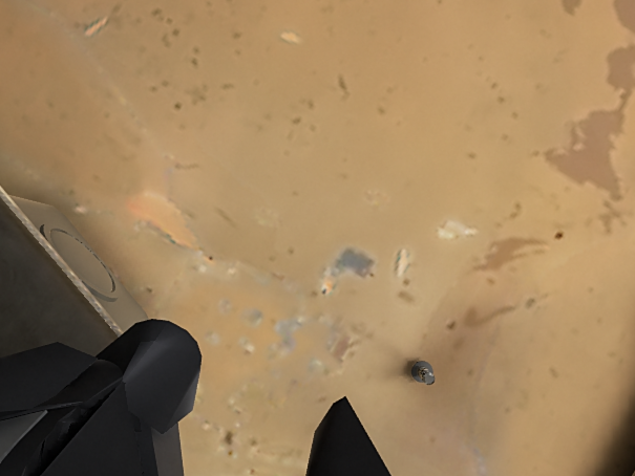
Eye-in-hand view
1. Please give distance of pixel (23, 264) from pixel (160, 390). I need it in inches. Digits only.
3.3
2. State how much farther from the camera pixel (23, 264) is than pixel (160, 390). I need it in inches. Digits only.
2.6
3. From this vantage point, how far off is pixel (117, 440), in inches? Digits only.
2.3
4. How much deeper does pixel (29, 223) sit in the image than pixel (176, 329), in inches? Digits only.
2.6
5. How far apart, point to point, are pixel (176, 329) and pixel (329, 439), in inches? Digits only.
1.2
